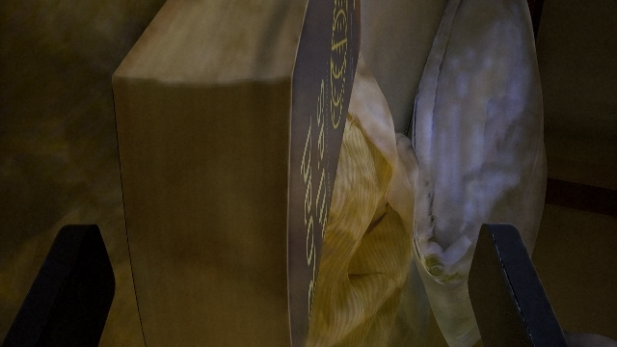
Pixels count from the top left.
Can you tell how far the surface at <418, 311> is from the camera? 1.114 meters.
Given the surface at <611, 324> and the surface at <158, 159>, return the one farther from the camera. The surface at <611, 324>.
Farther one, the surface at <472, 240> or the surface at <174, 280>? The surface at <472, 240>.
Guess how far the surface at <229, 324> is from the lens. 0.117 meters.
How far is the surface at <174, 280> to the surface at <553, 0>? 1.018 meters.
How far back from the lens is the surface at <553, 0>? 0.970 meters.
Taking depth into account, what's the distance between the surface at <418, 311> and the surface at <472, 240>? 0.497 meters.
